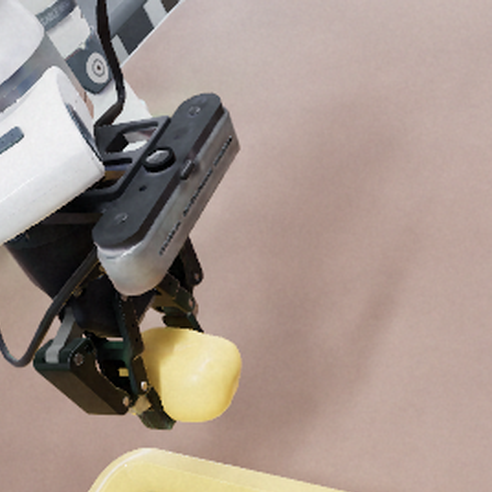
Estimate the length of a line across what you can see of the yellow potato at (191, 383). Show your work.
Physical size ≈ 5.8 cm
Edges: (191, 330), (191, 421)
Apparent size = 421 - 330 = 91 px
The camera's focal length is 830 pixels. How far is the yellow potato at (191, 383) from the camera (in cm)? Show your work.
Depth = focal length · physical size / apparent size = 830 · 5.8 / 91 = 52.9 cm
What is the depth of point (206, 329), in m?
0.781
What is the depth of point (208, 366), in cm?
50.6
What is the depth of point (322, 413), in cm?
64.9
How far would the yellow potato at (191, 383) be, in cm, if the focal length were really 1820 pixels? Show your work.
Depth = focal length · physical size / apparent size = 1820 · 5.8 / 91 = 116.0 cm
